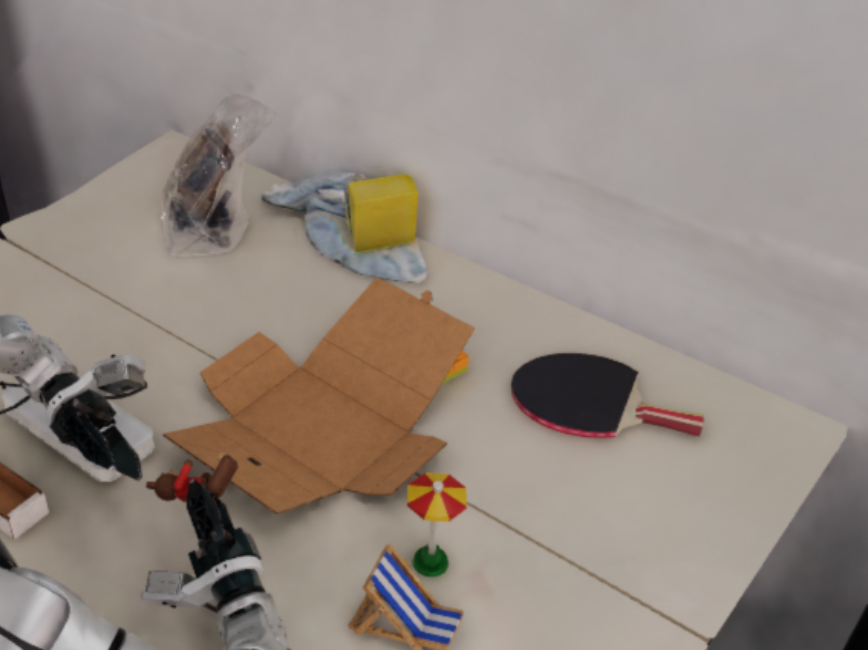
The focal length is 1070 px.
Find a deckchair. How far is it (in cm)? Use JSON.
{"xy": [389, 586], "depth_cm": 110.9}
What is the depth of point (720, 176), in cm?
133.1
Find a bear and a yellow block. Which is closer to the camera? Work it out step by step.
Bear: pixel (179, 490), depth ≈ 112.5 cm
Yellow block: pixel (397, 207), depth ≈ 162.2 cm
Comparison: 112.5 < 162.2
Answer: bear
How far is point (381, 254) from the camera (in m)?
1.654
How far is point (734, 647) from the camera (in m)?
1.776
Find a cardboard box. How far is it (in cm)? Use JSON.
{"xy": [14, 511], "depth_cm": 121.9}
